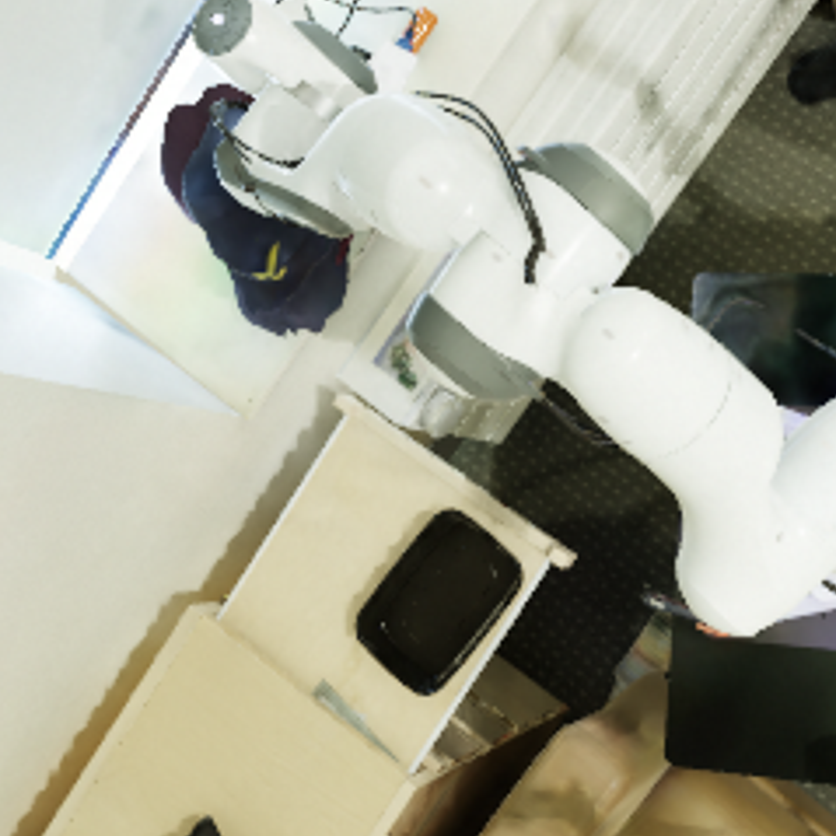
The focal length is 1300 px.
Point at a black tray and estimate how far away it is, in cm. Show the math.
Location: (449, 585)
Opposite edges: (385, 668), (491, 535)
Size in the image = √((491 − 385)² + (668 − 535)²) = 170 px
True size ≈ 21.7 cm
Depth = focal length × true size ÷ size in the image = 1300 × 21.7 ÷ 170 = 165.9 cm
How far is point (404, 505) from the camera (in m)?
1.722
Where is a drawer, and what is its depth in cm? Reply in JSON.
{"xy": [508, 690], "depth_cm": 218.1}
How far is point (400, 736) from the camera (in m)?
1.696
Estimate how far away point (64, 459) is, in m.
1.441
